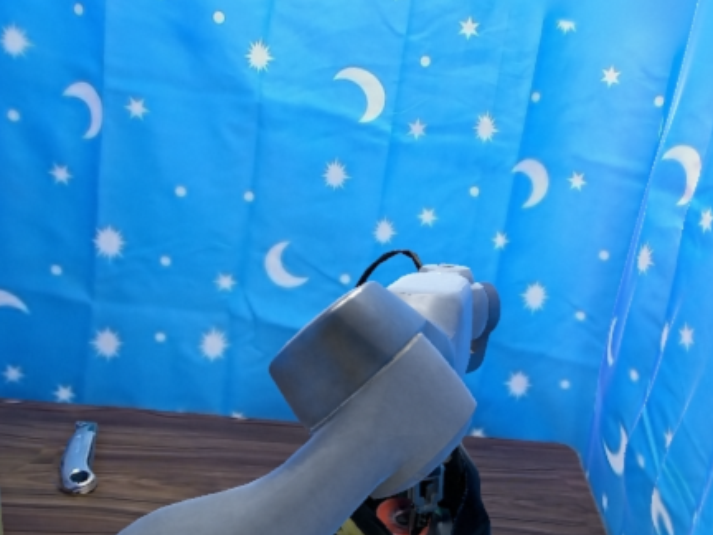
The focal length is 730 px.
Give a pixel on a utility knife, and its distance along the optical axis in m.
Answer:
(80, 448), 1.081 m

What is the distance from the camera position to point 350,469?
1.258ft

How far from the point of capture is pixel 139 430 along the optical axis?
1158 millimetres

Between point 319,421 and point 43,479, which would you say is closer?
point 319,421

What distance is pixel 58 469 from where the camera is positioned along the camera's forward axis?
1.060 meters

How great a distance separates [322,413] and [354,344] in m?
0.043

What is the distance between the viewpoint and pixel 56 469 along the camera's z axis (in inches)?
41.73

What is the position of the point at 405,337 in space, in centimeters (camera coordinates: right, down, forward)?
(2.9, 4.2, 42.7)

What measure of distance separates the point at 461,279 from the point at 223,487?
1.811 ft

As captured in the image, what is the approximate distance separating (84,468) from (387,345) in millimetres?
767

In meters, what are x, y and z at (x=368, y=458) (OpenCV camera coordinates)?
(0.007, 0.102, 0.390)

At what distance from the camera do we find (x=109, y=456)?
1.095 m

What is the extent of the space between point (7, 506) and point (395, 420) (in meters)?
0.778

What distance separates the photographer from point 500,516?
103.3 cm

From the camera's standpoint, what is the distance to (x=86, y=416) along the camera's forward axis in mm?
1179

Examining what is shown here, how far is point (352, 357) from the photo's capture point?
1.350 feet

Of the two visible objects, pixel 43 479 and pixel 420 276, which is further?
pixel 43 479

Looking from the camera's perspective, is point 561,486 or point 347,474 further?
point 561,486
